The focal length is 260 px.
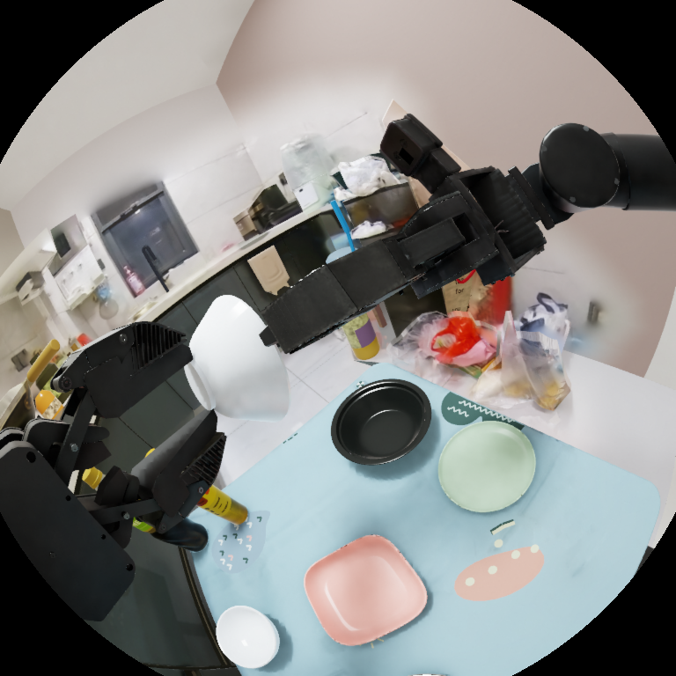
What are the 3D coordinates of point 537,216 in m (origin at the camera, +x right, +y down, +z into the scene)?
(0.185, -0.113, 0.175)

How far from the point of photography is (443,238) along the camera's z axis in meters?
0.13

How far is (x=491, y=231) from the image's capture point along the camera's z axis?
0.552 feet

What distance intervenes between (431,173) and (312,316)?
0.602 feet

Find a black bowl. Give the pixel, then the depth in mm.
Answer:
[376, 434], 409 mm

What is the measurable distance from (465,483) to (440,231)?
0.31 m

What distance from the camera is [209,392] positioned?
158 mm

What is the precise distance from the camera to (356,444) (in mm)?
398

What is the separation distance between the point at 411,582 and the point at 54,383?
0.37 meters

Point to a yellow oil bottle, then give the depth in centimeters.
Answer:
(213, 502), 30.8 centimeters

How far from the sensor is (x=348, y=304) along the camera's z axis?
12.0 cm

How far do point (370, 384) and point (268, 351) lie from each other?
31.2 centimetres

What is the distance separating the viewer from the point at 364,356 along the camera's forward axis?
50.70 inches

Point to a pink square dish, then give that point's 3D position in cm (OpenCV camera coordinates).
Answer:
[378, 603], at (4.8, 31.3, 19.3)

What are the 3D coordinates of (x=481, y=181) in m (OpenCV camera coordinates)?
(0.140, -0.152, 0.196)

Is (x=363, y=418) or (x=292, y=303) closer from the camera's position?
(x=292, y=303)

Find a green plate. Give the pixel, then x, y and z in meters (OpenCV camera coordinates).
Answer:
(502, 459), at (0.223, 0.166, 0.281)

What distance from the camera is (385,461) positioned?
31.8cm

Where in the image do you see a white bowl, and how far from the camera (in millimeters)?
(231, 326), 161 millimeters

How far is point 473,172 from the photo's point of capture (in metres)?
0.18

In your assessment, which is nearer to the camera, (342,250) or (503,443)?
(503,443)

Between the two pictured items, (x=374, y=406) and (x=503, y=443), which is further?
(x=374, y=406)
